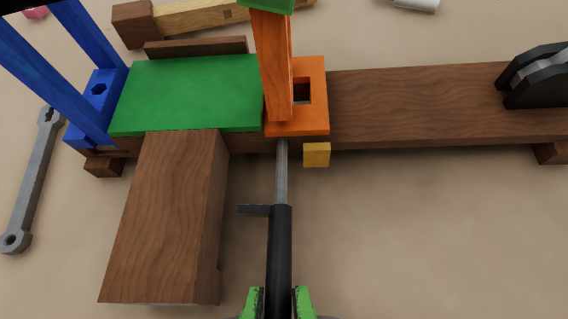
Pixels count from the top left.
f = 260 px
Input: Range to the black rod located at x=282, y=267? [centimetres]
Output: 14 cm
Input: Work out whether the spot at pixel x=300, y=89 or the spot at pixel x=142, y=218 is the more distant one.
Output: The spot at pixel x=300, y=89
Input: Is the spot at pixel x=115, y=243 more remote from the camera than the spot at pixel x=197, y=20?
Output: No
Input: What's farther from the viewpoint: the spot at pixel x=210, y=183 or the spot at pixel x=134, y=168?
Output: The spot at pixel x=134, y=168
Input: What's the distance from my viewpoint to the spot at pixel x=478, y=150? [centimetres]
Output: 22 cm
